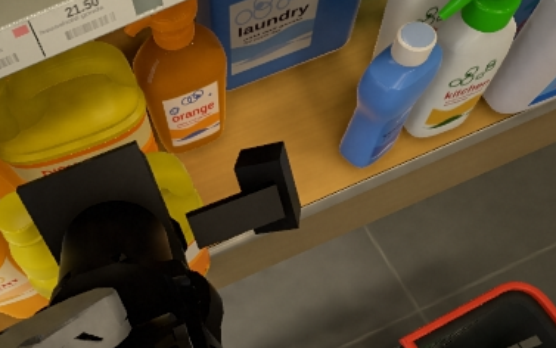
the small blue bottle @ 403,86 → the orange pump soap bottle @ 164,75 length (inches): 8
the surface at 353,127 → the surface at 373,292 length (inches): 10
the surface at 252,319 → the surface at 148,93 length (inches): 14
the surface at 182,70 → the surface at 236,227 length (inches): 9
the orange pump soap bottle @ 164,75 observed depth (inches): 18
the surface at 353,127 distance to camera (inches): 21
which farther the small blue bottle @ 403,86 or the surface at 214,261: surface at 214,261
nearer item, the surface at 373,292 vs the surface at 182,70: surface at 182,70
